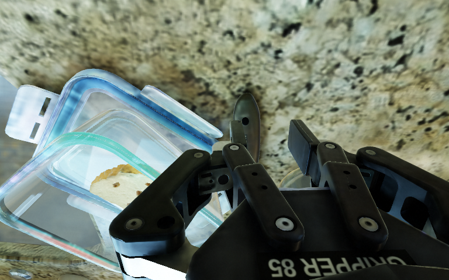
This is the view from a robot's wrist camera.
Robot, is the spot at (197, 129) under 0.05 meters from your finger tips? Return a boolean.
false
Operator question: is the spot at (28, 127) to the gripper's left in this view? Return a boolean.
true
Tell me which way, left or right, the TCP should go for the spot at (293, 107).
right
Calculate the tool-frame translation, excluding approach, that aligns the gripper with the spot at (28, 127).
0.206 meters to the left and 0.021 meters down
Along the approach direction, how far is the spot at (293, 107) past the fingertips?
0.047 meters
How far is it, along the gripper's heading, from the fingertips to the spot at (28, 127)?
0.061 meters
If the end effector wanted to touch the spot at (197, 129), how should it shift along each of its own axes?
0.050 meters to the left, 0.021 meters down and 0.052 meters forward
